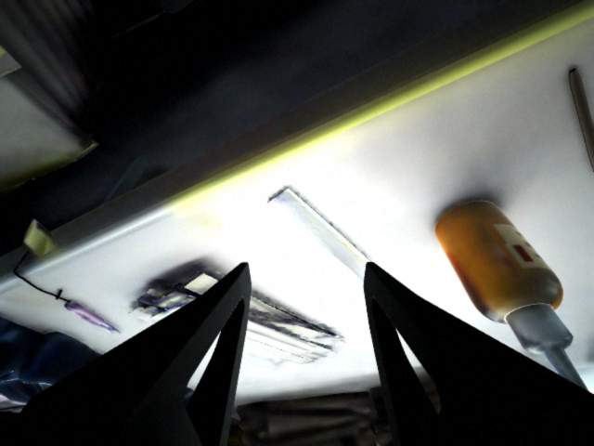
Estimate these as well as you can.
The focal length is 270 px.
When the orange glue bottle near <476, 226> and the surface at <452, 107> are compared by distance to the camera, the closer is the surface at <452, 107>.
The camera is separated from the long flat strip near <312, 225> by 29.5 centimeters.
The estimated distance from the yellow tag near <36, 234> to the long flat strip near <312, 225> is 32.6 centimeters.
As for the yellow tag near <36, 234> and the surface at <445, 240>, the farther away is the yellow tag near <36, 234>.
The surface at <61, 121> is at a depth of 31.9 centimeters.
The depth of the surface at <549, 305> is 21.4 centimeters.
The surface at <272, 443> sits 77.3 centimeters from the camera.
